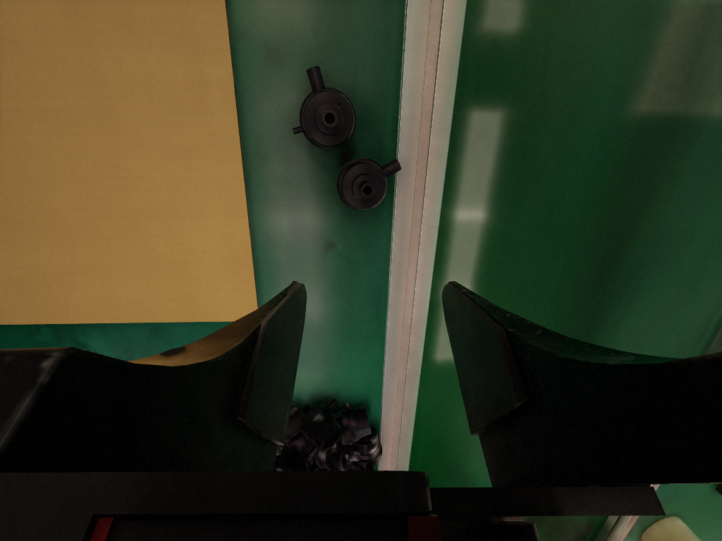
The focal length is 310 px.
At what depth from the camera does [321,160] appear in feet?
0.748

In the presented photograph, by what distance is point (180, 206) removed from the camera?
0.735 feet

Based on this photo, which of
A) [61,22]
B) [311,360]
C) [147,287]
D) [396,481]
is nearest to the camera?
[396,481]

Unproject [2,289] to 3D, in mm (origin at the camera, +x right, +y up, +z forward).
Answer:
(-271, -14, 230)

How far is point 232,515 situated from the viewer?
0.089 ft

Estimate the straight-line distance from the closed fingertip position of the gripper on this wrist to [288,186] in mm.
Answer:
128

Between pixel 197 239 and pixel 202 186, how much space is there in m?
0.042

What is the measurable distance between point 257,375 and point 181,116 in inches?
7.74

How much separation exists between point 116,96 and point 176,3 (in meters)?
0.067

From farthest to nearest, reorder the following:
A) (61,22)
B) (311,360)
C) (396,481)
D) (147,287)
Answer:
(311,360)
(147,287)
(61,22)
(396,481)

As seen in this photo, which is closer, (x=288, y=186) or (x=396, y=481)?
(x=396, y=481)

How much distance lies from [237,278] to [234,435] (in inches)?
7.56

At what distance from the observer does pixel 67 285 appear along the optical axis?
0.236m

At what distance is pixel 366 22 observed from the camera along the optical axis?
0.649ft

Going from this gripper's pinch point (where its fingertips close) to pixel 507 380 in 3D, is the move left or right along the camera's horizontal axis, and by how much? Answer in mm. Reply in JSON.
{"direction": "right", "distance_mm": 35}

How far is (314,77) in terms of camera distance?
0.585 feet

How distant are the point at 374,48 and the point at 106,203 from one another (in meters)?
0.215

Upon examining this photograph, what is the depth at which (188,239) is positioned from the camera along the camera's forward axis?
0.235m

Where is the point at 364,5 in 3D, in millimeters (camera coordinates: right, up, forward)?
(2, 169, 194)

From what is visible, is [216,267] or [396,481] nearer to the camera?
[396,481]

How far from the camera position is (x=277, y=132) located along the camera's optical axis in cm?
21.6

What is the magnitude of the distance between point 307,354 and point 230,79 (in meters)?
0.232

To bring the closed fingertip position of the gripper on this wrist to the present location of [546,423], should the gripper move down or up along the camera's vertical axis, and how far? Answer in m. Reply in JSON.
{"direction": "down", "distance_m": 0.031}

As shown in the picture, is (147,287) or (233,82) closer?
(233,82)

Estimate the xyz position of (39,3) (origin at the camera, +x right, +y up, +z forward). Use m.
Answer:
(-0.180, 0.150, 0.171)

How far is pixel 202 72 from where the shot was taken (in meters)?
0.194

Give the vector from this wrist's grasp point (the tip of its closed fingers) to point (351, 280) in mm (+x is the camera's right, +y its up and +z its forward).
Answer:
(-14, -4, 129)
